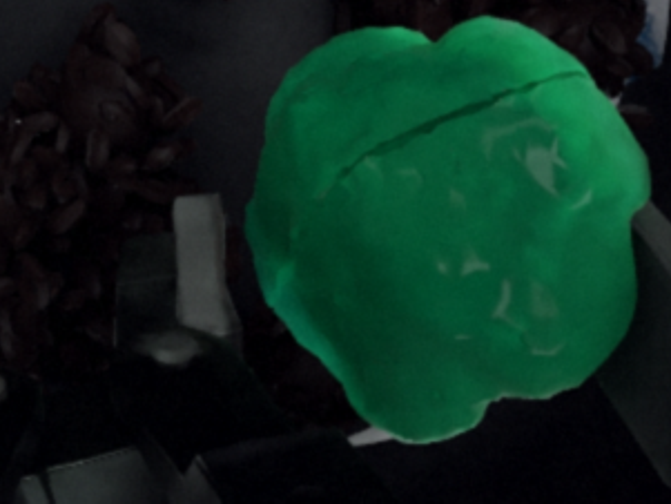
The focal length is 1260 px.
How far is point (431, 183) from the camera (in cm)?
14.2
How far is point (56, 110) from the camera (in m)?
0.25
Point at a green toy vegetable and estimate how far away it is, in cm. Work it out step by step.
Pixel: (384, 266)
Edge pixels: (314, 49), (583, 380)
Apparent size = √((583 − 314)² + (380 − 49)²) = 427 px
Physical size ≈ 5.3 cm
Distance = focal length × physical size / apparent size = 1260 × 5.3 / 427 = 15.6 cm
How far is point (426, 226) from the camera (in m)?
0.14
